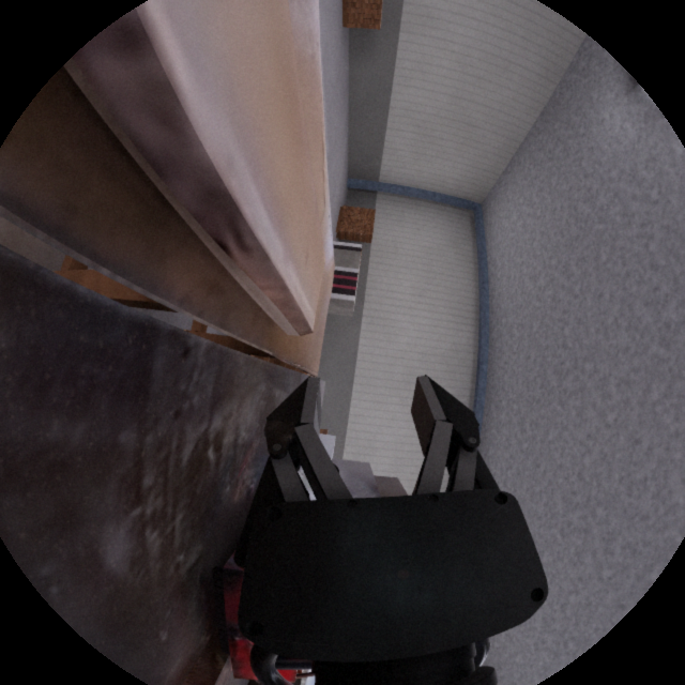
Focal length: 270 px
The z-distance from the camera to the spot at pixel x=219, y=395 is 25 centimetres.
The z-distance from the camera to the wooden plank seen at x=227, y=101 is 8 centimetres.
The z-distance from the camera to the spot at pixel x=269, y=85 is 10 centimetres.
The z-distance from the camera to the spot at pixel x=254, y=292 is 25 centimetres.
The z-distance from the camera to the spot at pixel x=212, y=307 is 23 centimetres.
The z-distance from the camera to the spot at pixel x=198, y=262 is 19 centimetres.
